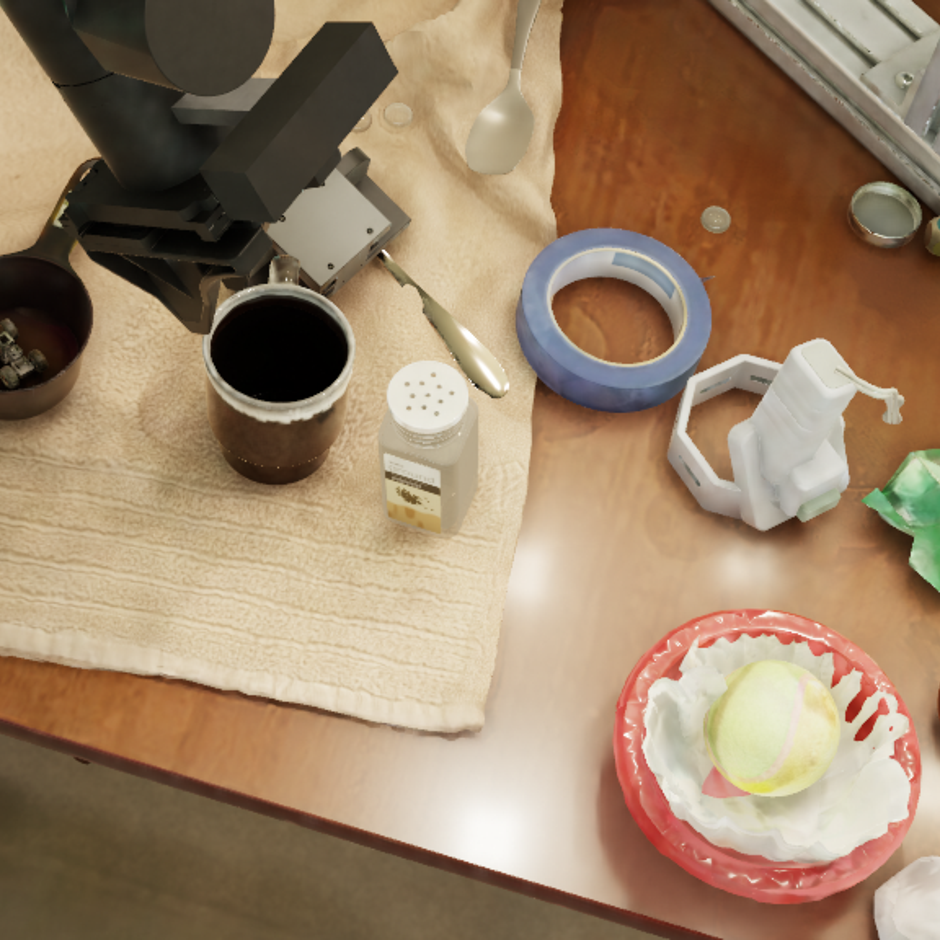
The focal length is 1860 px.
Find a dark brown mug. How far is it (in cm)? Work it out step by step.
Location: (292, 376)
Endpoints: (279, 256), (279, 484)
Span in pixels = 484 - 256 = 228 px
Physical span ≈ 11.8 cm
Distance = focal length * physical span / span in pixels = 1860 * 11.8 / 228 = 96.3 cm
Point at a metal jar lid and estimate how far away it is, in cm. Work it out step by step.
Location: (870, 209)
Endpoints: (851, 198), (916, 231)
Span in pixels = sqrt((916 - 851)^2 + (231 - 198)^2) = 73 px
Physical span ≈ 4.4 cm
Distance = focal length * physical span / span in pixels = 1860 * 4.4 / 73 = 112.1 cm
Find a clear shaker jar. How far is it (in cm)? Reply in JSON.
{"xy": [420, 496], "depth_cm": 93.2}
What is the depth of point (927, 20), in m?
1.16
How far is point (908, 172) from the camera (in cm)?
113.0
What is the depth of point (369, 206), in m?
1.00
